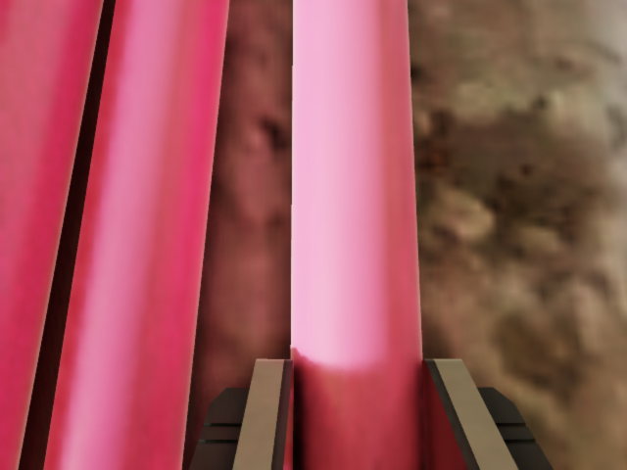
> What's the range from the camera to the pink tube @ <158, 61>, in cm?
11.6 centimetres
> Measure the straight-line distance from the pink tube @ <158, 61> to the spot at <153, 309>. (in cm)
4.9 centimetres
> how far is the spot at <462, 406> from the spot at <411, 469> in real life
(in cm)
1.6 centimetres
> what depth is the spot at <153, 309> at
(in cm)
10.6 centimetres
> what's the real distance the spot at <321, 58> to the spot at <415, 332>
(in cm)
5.5 centimetres
